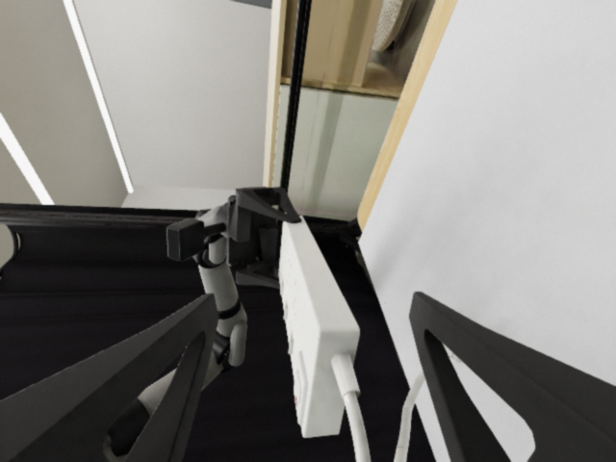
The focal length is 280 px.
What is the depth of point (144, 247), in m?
1.681
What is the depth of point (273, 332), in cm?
151.2
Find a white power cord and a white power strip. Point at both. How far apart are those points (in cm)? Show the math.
White power cord: pixel (350, 403), depth ≈ 13.7 cm
White power strip: pixel (328, 315), depth ≈ 16.5 cm
Offset across the image ≈ 3.6 cm
Depth offset = 16.5 - 13.7 = 2.8 cm
Straight-line distance = sqrt(offset across the image^2 + depth offset^2) = sqrt(3.6^2 + 2.8^2) = 4.6 cm
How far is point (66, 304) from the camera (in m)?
1.392
